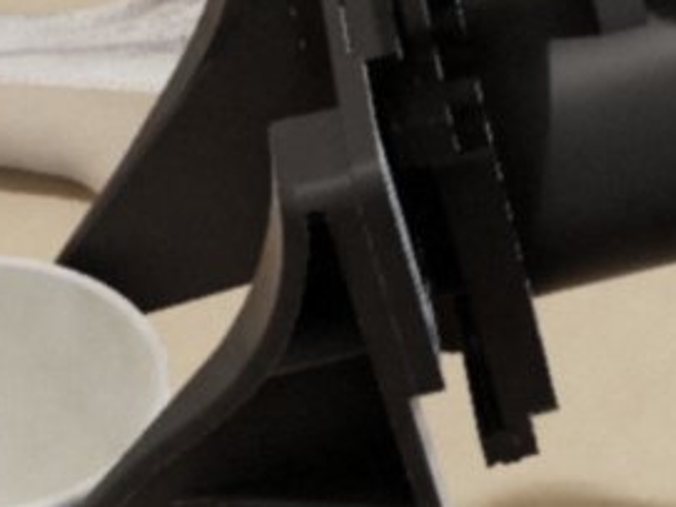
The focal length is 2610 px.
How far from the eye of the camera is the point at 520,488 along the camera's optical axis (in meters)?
0.627

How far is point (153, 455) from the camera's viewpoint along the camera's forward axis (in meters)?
0.463

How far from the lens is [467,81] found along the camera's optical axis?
1.417ft

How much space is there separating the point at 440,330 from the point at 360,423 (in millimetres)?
54

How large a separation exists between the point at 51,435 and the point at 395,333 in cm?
15.6

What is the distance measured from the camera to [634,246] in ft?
1.528

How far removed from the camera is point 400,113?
1.405ft

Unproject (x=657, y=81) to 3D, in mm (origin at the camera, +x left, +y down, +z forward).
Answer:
(-55, -30, 453)

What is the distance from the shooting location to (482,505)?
0.622 m

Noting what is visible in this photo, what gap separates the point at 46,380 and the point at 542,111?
148 millimetres

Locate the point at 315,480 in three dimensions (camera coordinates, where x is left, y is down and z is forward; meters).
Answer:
(0.004, 0.041, 0.467)

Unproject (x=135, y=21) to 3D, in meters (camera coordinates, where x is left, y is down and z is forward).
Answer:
(0.055, -0.064, 0.716)

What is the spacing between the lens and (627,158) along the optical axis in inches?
17.91

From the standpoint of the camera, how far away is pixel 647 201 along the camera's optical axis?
45.9 cm

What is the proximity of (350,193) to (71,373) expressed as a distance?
0.513ft

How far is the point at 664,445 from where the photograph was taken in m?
0.640
